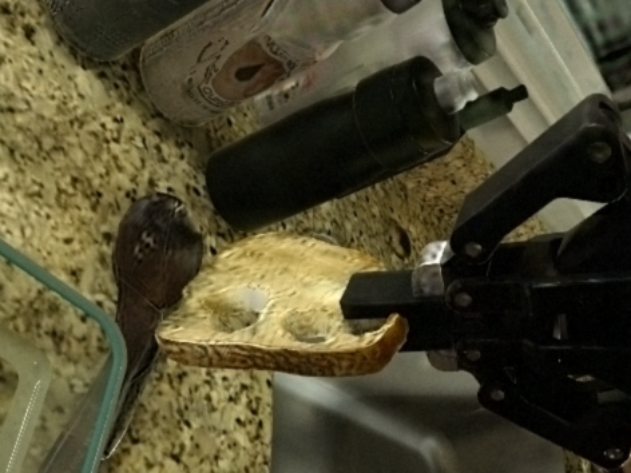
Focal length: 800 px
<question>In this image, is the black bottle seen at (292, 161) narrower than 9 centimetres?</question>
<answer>Yes.</answer>
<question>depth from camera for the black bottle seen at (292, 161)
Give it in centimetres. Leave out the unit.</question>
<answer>58.9</answer>
